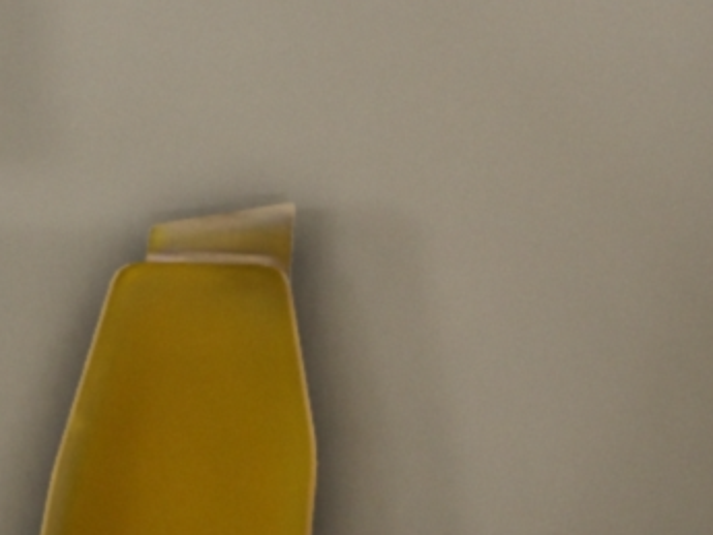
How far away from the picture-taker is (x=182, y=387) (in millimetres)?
158

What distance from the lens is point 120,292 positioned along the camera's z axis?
16.3cm

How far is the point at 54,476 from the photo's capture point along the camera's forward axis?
15.4 cm

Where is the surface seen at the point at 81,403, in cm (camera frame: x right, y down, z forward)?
(-3.4, 1.7, 15.7)

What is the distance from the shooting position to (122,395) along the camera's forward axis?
0.516 feet

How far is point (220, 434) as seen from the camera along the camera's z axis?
156 millimetres

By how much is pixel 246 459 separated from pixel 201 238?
3.3 cm

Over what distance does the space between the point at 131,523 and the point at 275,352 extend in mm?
28

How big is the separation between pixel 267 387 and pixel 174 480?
0.054ft

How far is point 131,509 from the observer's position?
151mm

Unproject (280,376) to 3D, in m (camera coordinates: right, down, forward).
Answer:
(-0.010, 0.014, 0.160)

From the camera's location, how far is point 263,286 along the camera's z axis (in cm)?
16.6

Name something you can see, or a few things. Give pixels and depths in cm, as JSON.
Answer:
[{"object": "yellow utility knife", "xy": [224, 527], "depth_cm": 15.2}]

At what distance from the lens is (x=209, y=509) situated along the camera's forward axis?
15.2 centimetres

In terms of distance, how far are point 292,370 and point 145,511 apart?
0.084ft
